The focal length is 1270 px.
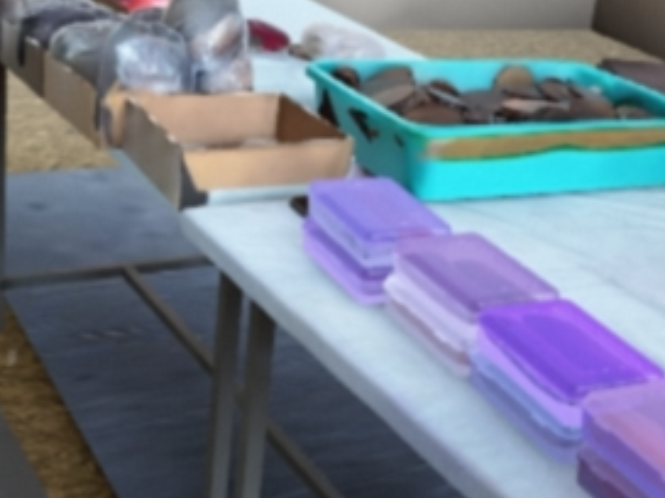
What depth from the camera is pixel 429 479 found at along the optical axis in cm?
230.8

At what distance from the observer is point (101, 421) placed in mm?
2399

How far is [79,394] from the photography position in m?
2.48

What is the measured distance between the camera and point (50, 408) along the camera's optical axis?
2.46 m

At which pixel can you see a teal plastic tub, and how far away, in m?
(541,169), 1.609 m

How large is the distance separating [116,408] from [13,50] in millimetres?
798

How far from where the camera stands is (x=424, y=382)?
3.710ft

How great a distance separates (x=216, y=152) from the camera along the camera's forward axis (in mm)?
1477

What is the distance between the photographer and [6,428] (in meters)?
2.21

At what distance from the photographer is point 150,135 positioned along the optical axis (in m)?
1.55

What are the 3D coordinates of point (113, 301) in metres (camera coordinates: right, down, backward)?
(-0.481, 0.115, -2.865)

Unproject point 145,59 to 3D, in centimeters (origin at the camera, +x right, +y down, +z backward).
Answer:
(-23.5, -24.0, -162.3)

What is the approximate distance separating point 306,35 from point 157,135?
0.75m

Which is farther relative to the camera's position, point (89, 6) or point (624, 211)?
point (89, 6)

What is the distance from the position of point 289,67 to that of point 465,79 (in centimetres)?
36.6

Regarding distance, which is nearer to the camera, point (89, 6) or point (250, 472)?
point (250, 472)

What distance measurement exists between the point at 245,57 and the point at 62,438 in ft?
3.10

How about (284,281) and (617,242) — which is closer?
(284,281)
